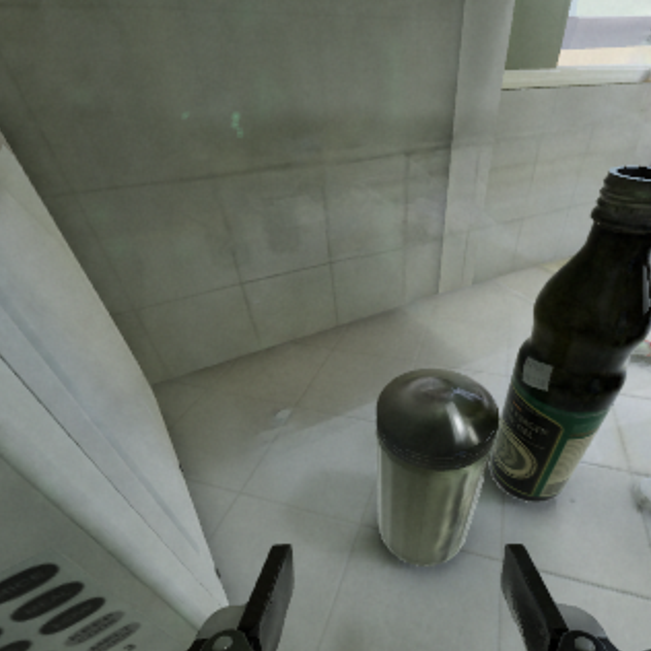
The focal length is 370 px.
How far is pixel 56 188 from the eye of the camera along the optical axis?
358 mm

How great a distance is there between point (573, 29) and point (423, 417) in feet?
1.85

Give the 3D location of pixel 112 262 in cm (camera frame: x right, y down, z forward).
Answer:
(-18.7, -4.9, 39.4)

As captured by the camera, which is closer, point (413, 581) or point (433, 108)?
point (413, 581)

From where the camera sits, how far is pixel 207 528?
28.9 cm

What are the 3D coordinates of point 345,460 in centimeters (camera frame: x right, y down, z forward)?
(2.3, 12.9, 32.4)

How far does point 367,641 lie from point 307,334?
0.36m

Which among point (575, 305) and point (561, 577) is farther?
point (561, 577)

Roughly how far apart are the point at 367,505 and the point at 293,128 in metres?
0.36

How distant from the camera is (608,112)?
531mm

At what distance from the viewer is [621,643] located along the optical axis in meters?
0.17

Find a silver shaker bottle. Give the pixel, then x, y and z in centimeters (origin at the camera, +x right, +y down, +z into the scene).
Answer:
(431,532), at (6.8, 13.1, 20.2)

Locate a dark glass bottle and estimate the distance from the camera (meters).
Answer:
(544, 392), 0.202 meters

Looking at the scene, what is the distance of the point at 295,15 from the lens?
1.201 ft

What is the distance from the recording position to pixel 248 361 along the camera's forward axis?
476 millimetres

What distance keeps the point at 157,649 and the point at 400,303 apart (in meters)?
0.48

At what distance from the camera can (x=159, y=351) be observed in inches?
17.55

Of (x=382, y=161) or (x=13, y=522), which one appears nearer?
(x=13, y=522)

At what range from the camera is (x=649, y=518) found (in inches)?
8.97
